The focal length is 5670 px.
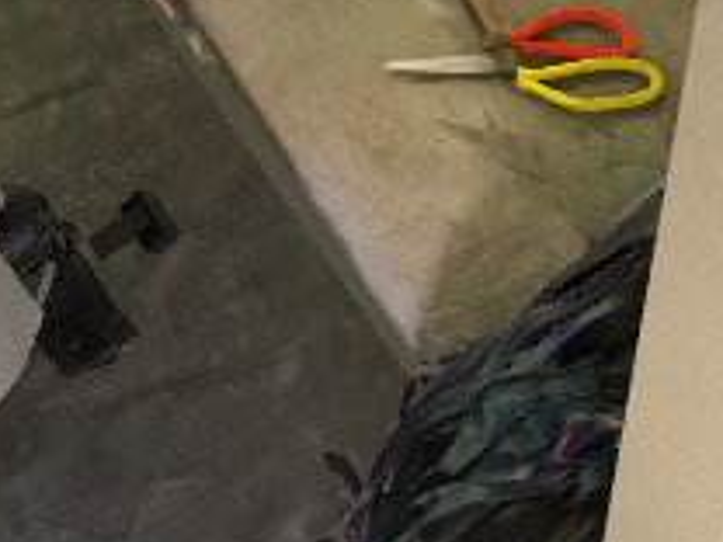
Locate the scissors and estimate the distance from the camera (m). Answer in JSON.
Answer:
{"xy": [464, 67], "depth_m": 4.479}

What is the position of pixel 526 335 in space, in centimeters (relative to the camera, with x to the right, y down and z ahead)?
(12.2, 4.8, 420.6)

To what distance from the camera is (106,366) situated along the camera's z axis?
4.393 m

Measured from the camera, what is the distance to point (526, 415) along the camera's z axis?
419.0 cm

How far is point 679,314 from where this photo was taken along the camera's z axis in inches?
127.09

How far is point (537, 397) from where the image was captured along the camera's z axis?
13.693 ft

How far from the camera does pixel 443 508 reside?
4.153 metres

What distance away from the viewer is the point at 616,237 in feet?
14.297

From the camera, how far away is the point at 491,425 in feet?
13.730

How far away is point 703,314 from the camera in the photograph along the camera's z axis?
10.544 feet

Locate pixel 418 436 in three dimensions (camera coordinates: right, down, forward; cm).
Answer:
(4.3, 12.4, 426.1)
